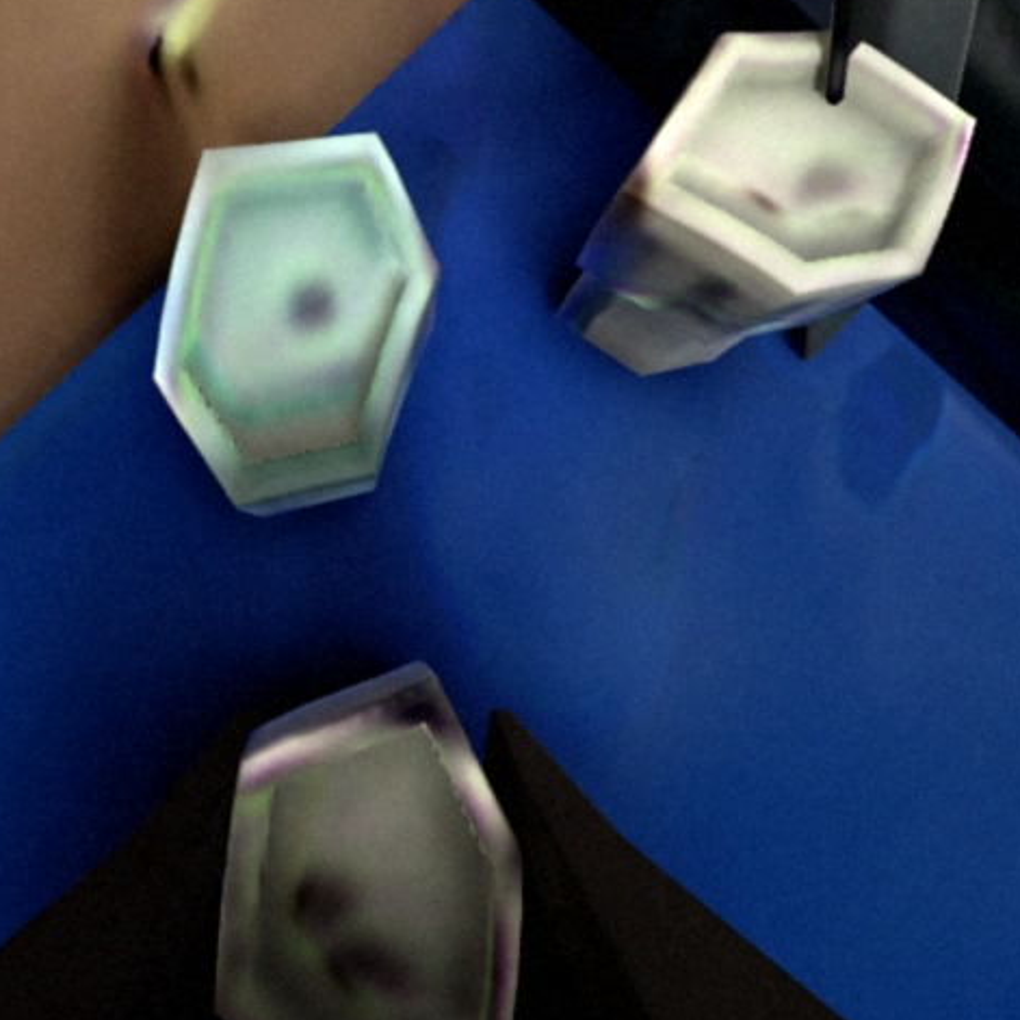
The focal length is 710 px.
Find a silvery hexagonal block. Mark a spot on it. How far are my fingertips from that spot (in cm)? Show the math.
Where the fingertips would meet: pixel (376, 740), depth ≈ 10.6 cm
Silvery hexagonal block: pixel (369, 899), depth ≈ 8.5 cm
Forward = object depth - fingertip depth = 8.5 - 10.6 = -2.1 cm
Right of the fingertips ≈ 0.0 cm
Down from the fingertips ≈ 1.2 cm
Distance = √(forward² + right² + down²) = √((-2.1)² + 0.0² + 1.2²) = 2.4 cm
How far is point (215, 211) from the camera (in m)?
0.098
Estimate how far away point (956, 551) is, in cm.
14.8
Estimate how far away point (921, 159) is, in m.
0.105
